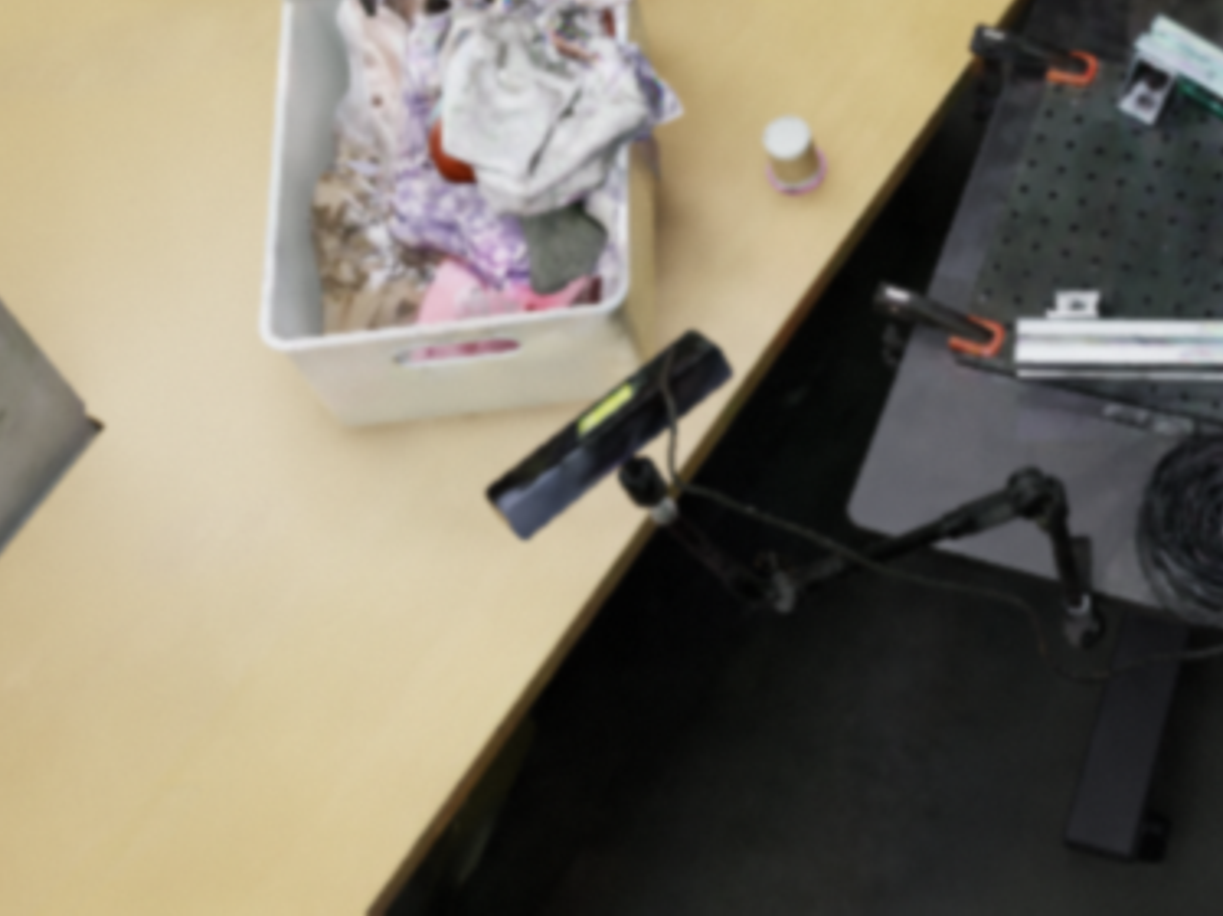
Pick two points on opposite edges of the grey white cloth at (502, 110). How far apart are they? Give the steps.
True size ≈ 15.4 cm
Edges: (438, 73), (608, 172)
Size in pixels = √((608 − 438)² + (172 − 73)²) = 197 px
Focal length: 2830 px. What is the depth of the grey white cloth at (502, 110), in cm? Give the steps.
Distance from the camera = focal length × true size ÷ size in pixels = 2830 × 15.4 ÷ 197 = 221.2 cm
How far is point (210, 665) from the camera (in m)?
2.235
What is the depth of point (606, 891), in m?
2.867
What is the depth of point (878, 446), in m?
2.252
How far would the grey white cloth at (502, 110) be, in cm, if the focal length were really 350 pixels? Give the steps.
Distance from the camera = focal length × true size ÷ size in pixels = 350 × 15.4 ÷ 197 = 27.4 cm
